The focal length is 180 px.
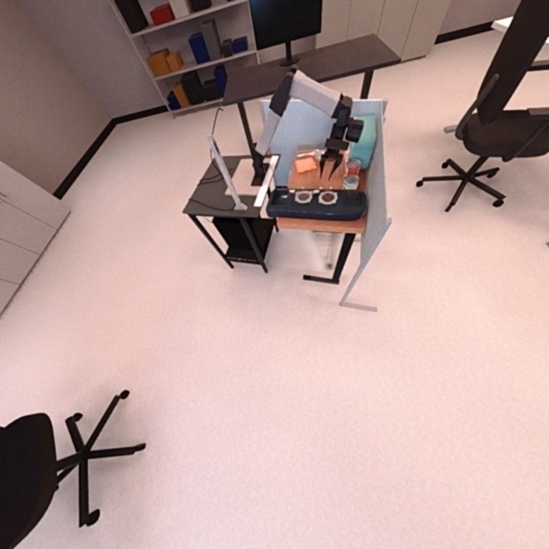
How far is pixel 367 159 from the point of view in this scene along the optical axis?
85.9 cm

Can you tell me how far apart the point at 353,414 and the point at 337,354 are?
1.085 ft

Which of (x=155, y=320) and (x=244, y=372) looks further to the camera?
(x=155, y=320)

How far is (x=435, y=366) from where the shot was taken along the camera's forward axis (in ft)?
3.54

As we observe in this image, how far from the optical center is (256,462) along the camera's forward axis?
1019 millimetres

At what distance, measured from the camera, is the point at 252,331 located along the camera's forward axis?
1.36 m

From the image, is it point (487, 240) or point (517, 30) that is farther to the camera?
point (487, 240)

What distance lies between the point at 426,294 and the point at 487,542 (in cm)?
115.9

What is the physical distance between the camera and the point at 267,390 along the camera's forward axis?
1168 mm

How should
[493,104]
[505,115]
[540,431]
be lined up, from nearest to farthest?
[540,431]
[493,104]
[505,115]

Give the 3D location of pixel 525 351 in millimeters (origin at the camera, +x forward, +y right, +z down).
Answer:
(1041, 1487, 455)

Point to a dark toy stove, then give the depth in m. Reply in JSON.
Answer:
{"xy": [280, 200], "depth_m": 0.902}

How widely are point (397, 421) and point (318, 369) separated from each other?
484 millimetres

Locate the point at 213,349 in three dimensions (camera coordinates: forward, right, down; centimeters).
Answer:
(134.6, -46.8, 57.7)

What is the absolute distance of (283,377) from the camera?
118.6 cm

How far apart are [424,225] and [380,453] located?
1666 mm

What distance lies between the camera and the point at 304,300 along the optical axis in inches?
55.09

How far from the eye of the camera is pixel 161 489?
3.401 feet
